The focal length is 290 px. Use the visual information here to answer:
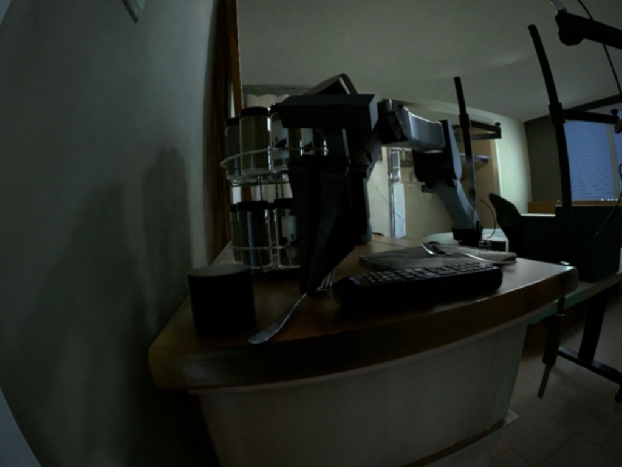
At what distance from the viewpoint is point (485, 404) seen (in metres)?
0.317

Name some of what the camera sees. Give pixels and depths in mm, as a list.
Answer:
- black cylinder (223, 299): 203 mm
- fork (285, 315): 233 mm
- remote control (370, 296): 230 mm
- seasoning rack (267, 273): 406 mm

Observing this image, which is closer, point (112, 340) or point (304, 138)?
point (112, 340)

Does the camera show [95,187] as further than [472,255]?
No

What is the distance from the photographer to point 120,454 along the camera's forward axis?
0.124 metres

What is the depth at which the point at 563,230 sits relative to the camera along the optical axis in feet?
1.813

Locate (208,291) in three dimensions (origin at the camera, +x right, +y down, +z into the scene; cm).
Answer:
(-7.6, 4.3, 20.0)

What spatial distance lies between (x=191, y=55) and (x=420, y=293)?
518 mm

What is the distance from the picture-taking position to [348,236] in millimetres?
307

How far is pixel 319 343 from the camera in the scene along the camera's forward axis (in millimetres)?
197

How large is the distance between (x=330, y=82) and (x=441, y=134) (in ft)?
1.027

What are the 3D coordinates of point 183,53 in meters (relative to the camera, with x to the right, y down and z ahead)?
(-0.201, -0.283, 0.362)

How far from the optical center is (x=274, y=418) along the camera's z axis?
25.4 centimetres

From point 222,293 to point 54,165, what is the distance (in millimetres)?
143

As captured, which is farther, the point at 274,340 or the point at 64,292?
the point at 274,340

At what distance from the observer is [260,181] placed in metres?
0.420

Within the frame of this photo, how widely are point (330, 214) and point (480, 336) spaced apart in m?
0.217

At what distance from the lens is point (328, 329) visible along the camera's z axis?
211mm
